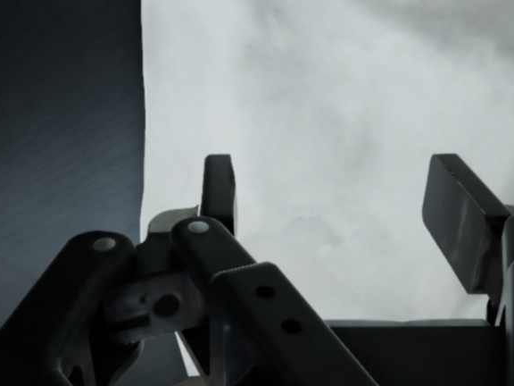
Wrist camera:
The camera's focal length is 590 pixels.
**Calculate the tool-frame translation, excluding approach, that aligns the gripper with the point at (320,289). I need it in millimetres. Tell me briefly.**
Shift 25 mm to the right and 119 mm down.

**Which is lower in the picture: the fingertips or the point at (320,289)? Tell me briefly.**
In the picture, the point at (320,289) appears lower than the fingertips.

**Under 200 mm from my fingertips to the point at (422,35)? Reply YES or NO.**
YES

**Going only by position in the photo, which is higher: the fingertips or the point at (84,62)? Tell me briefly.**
In the photo, the point at (84,62) appears higher than the fingertips.

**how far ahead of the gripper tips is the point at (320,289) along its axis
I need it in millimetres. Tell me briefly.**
Close to 108 mm.

